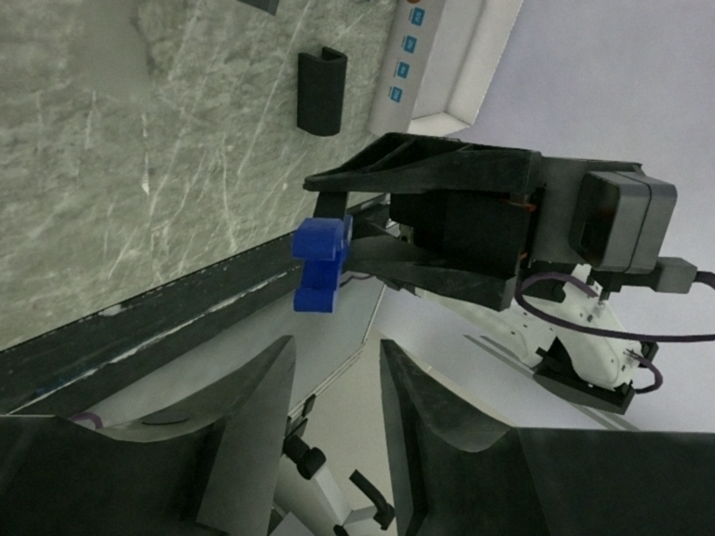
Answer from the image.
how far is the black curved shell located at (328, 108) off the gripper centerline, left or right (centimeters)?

1.9 cm left, roughly.

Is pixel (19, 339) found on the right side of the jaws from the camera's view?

nope

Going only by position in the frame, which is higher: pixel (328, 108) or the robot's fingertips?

In the frame, pixel (328, 108) appears higher than the robot's fingertips.

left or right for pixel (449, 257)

Right, judging by the image.

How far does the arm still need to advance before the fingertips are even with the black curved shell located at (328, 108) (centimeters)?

Around 32.4 cm to go.

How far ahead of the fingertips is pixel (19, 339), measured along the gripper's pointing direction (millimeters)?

Approx. 95 mm.

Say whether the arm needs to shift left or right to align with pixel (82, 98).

From what I can see, left.

